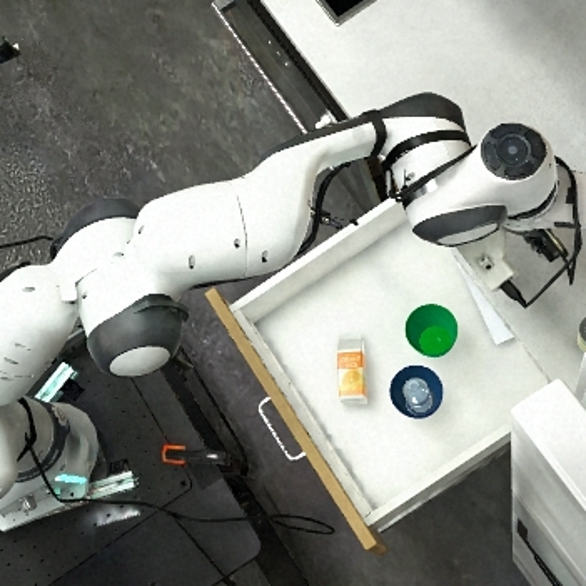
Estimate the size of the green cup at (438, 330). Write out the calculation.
Physical size ≈ 7.9 cm
Edge pixels: (406, 330), (457, 330)
Apparent size = 457 − 406 = 51 px
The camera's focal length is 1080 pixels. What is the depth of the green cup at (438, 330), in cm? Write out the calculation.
Depth = focal length × physical size / apparent size = 1080 × 7.9 / 51 = 167.3 cm
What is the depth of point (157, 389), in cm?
174.3
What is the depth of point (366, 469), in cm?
164.1
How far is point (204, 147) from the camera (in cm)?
270.3
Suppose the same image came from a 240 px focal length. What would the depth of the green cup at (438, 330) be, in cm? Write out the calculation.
Depth = focal length × physical size / apparent size = 240 × 7.9 / 51 = 37.2 cm
